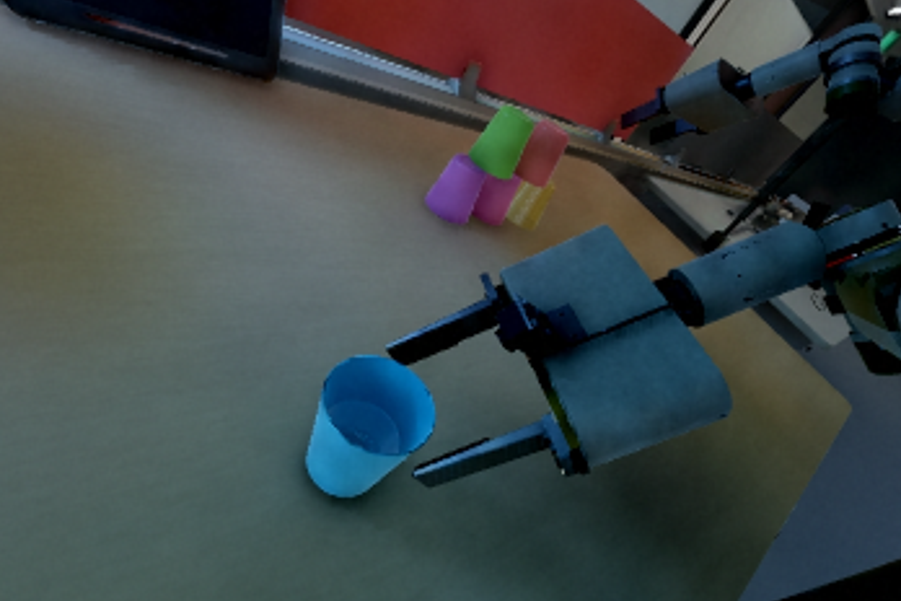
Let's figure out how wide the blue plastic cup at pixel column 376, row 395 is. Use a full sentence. The true width of the blue plastic cup at pixel column 376, row 395 is 0.093 meters.
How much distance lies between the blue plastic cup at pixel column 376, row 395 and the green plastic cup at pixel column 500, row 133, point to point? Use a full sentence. distance from the blue plastic cup at pixel column 376, row 395 to the green plastic cup at pixel column 500, row 133 is roughly 0.445 meters
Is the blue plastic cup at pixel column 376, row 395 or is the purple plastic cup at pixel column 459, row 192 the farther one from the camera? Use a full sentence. Comparing how far the blue plastic cup at pixel column 376, row 395 and the purple plastic cup at pixel column 459, row 192 are from the camera, the farther is the purple plastic cup.
